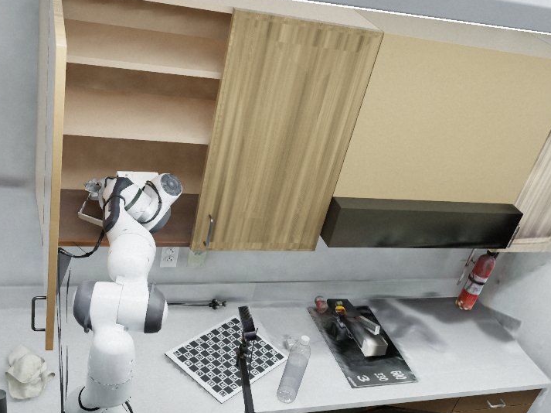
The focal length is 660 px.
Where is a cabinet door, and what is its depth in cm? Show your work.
Pixel: (318, 75)
Opposite edges: (266, 250), (308, 18)
Span in the image = √((308 − 266)² + (250 − 18)²) = 236 px
Real span ≈ 75.2 cm
Depth = focal length × real span ÷ span in the image = 660 × 75.2 ÷ 236 = 210.3 cm
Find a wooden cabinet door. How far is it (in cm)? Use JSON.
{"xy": [60, 42], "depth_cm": 124.0}
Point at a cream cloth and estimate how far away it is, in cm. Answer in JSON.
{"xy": [24, 369], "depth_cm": 216.7}
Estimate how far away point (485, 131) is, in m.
2.266
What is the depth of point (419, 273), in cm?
313.1
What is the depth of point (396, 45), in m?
1.952
